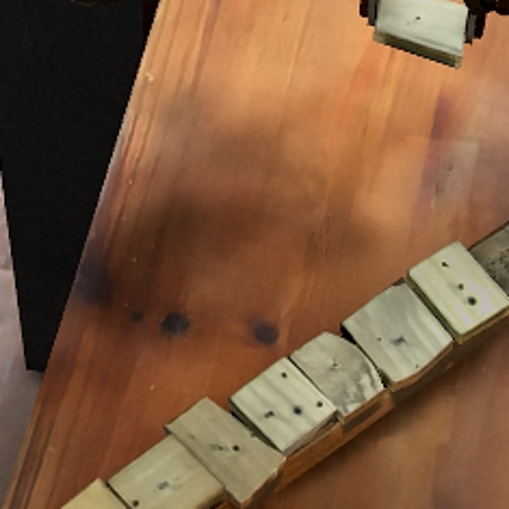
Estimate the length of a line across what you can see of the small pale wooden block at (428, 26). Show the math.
Actual span ≈ 6.7 cm
Endpoints: (379, 12), (465, 38)
Span in the image = √((465 - 379)² + (38 - 12)²) = 90 px
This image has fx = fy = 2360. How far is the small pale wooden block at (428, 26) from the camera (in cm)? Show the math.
Distance from the camera = focal length · actual span / span in the image = 2360 · 6.7 / 90 = 175.7 cm
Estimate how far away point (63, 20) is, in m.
1.968
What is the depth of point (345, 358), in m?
1.624
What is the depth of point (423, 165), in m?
1.781
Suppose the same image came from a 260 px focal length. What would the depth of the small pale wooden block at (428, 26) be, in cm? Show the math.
Distance from the camera = focal length · actual span / span in the image = 260 · 6.7 / 90 = 19.4 cm
